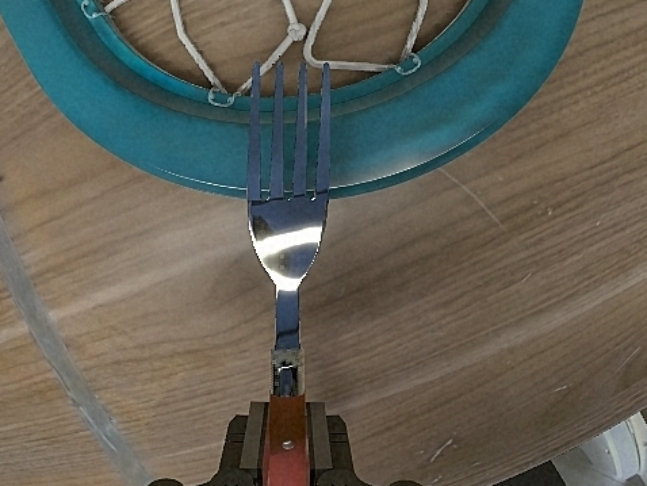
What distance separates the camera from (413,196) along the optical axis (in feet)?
0.68

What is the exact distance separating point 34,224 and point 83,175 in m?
0.04

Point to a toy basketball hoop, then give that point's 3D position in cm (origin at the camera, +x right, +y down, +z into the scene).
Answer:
[425,104], at (3.8, -5.0, 15.8)

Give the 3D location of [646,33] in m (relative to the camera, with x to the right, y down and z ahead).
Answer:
(0.181, -0.112, 0.186)

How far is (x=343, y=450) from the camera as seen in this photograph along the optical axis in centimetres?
13.5

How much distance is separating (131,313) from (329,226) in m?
0.11

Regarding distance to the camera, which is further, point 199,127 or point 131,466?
point 131,466

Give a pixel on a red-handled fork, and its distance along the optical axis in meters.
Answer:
(293, 237), 0.137 meters

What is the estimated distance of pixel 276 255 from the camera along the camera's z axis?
0.451 ft

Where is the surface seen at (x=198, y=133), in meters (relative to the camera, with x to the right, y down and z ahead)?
(-0.047, -0.041, 0.160)

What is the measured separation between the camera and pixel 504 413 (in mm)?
246

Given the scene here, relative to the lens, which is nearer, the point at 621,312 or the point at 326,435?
the point at 326,435

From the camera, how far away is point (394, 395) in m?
0.24

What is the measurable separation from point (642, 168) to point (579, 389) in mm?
138

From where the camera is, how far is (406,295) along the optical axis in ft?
0.73

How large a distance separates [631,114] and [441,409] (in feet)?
0.64

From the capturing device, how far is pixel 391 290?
0.22 m

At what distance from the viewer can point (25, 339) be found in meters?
0.22

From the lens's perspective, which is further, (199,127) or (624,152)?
(624,152)
